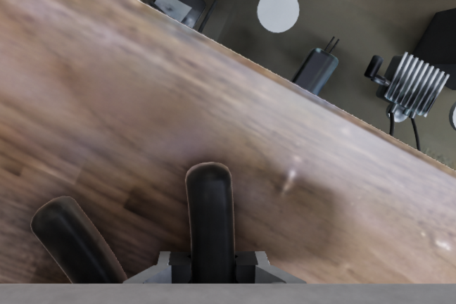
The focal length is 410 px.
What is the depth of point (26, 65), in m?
0.189
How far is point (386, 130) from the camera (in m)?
1.074
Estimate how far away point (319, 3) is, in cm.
101.0
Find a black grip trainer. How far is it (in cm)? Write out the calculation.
Pixel: (210, 199)
Edges: (190, 224), (234, 221)
Size in the image = √((234 − 190)² + (224 − 221)²) = 44 px
True size ≈ 1.9 cm
Depth = focal length × true size / size in the image = 410 × 1.9 / 44 = 17.7 cm
